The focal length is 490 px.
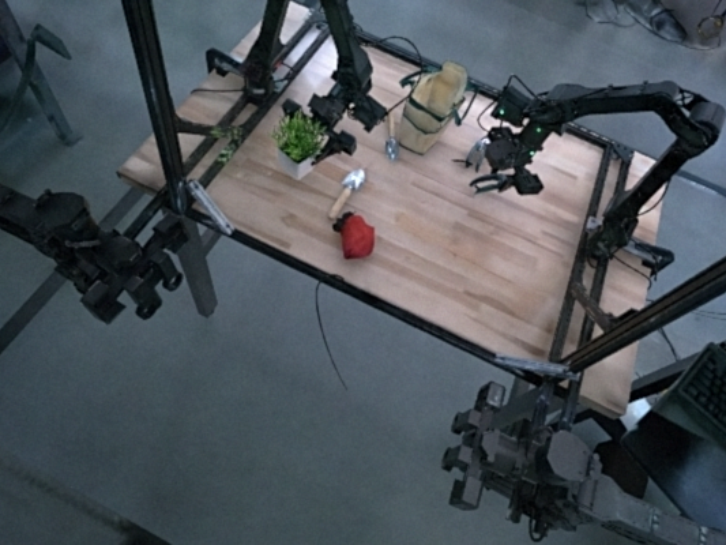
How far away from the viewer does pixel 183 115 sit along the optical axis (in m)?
1.214

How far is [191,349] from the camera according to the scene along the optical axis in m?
1.826

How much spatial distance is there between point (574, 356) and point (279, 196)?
710 millimetres

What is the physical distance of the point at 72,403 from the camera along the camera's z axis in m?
1.680

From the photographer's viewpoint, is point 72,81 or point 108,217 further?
point 72,81

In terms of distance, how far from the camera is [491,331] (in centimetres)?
106.2

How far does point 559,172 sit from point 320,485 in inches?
49.01

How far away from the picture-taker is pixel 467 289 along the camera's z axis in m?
1.102

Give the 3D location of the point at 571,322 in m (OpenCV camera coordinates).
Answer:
(0.465, 0.111, 1.103)

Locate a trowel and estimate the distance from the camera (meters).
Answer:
[354, 183], 1.182 meters

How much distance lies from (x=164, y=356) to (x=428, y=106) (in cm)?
126.1

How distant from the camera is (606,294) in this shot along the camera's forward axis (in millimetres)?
1151

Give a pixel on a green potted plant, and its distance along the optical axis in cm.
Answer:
(292, 156), 101.4 cm

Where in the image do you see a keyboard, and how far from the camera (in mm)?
(718,379), 996 mm

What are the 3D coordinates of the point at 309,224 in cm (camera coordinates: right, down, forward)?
(-12.0, -11.0, 112.1)

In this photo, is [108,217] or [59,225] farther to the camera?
[108,217]

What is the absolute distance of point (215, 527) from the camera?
5.160 ft

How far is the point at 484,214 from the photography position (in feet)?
3.966

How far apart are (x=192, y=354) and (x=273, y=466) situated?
49.9 cm
